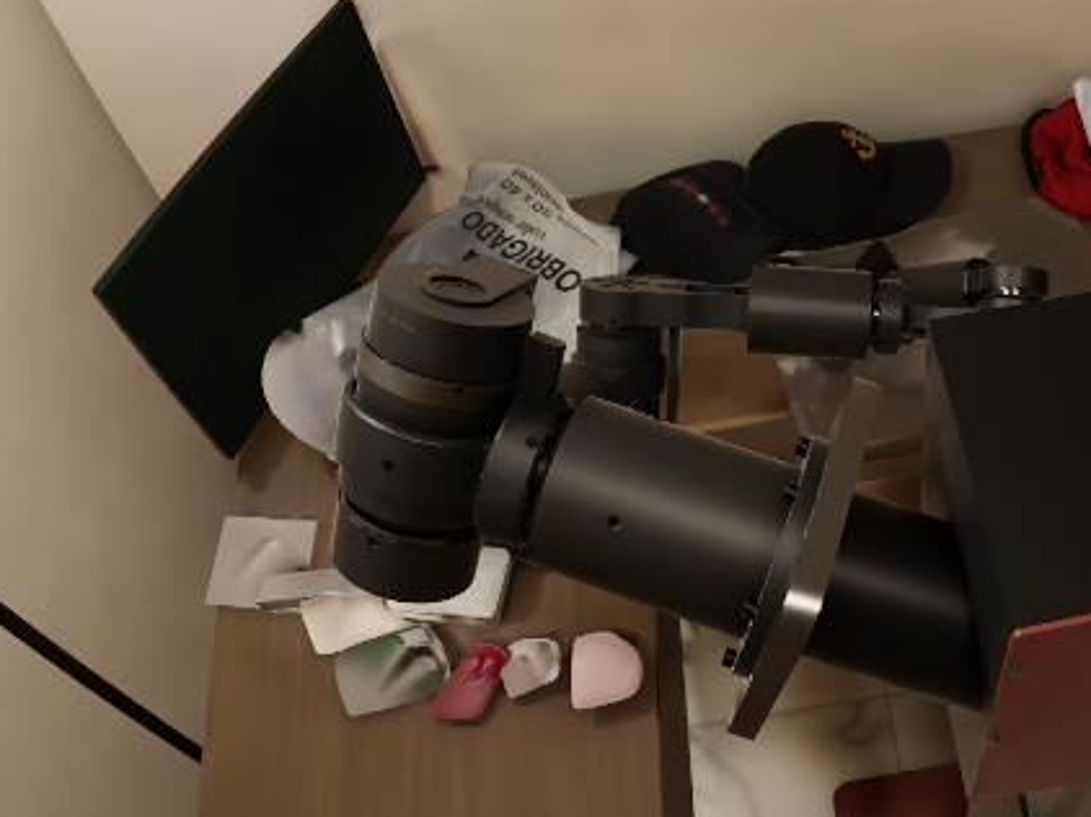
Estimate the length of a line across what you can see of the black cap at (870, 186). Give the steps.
Physical size ≈ 23.6 cm
Edges: (745, 186), (948, 186)
Apparent size = 948 − 745 = 203 px
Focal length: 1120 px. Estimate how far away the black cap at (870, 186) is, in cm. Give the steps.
Distance from the camera = focal length × physical size ÷ apparent size = 1120 × 23.6 ÷ 203 = 130.2 cm
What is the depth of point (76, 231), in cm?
110.5
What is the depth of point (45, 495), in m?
0.981
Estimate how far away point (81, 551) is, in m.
1.026
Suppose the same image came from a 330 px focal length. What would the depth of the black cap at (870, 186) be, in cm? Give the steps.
Distance from the camera = focal length × physical size ÷ apparent size = 330 × 23.6 ÷ 203 = 38.4 cm
